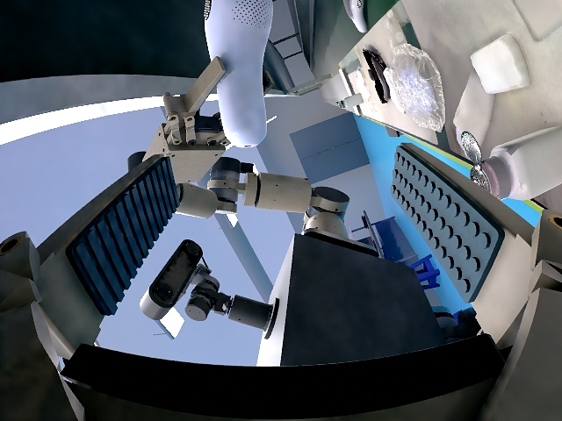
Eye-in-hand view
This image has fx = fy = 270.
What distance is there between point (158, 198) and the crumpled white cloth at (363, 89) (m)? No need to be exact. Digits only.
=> 1.23
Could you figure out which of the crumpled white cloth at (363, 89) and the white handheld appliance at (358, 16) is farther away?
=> crumpled white cloth
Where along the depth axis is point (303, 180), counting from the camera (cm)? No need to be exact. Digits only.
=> 71
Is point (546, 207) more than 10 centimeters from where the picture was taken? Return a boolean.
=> true
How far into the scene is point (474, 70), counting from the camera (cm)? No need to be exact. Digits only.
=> 28
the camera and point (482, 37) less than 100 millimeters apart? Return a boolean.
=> false
